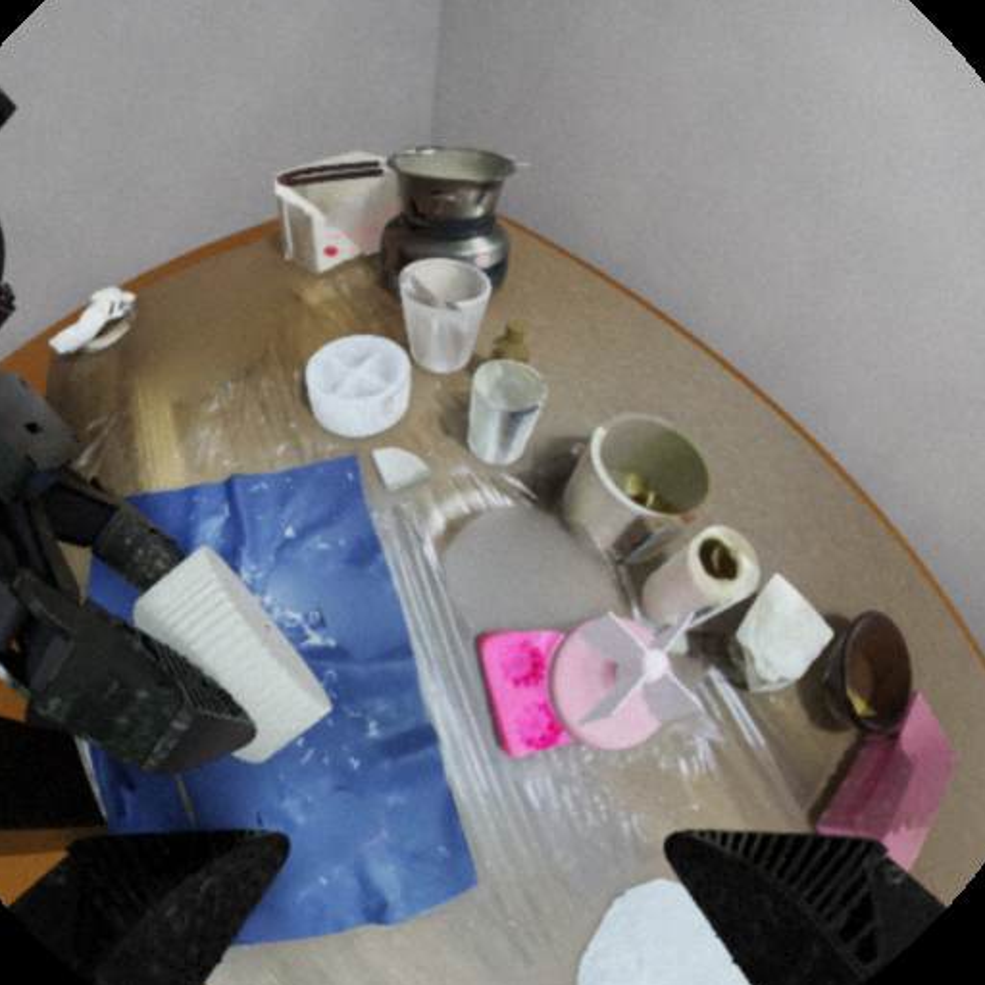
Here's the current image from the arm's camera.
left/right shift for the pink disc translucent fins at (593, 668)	Right: 7.3 centimetres
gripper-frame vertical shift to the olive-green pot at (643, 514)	Up: 6.9 centimetres
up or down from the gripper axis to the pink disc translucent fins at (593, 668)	Down
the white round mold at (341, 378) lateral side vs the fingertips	Left
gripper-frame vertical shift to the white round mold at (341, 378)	Up: 18.4 centimetres
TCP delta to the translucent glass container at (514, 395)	Right: 3.1 centimetres; up: 16.3 centimetres; forward: 24.4 centimetres
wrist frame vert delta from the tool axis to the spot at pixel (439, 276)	Up: 29.0 centimetres
